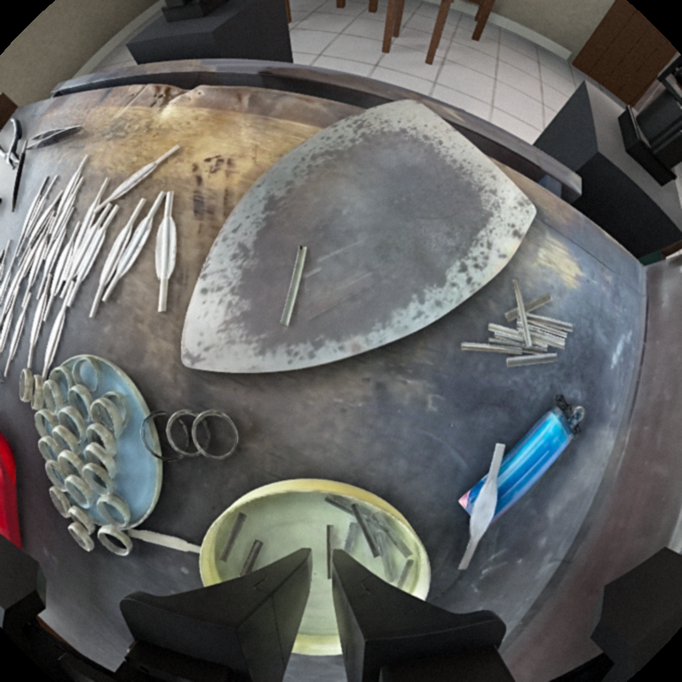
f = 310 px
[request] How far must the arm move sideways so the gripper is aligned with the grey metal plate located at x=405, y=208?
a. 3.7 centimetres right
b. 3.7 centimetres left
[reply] a
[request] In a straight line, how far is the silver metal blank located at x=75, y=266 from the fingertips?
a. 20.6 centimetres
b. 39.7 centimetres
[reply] a
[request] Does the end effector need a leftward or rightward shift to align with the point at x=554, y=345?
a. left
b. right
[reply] b
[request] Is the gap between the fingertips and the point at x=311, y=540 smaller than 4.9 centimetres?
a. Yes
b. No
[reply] a
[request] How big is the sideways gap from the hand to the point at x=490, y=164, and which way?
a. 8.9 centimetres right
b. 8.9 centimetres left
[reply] a
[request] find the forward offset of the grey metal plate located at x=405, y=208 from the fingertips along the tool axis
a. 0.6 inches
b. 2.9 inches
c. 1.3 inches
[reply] a
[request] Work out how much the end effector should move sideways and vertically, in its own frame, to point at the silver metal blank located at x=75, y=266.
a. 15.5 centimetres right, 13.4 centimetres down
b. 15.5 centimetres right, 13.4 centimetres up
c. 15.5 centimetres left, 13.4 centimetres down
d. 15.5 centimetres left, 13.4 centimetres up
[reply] d
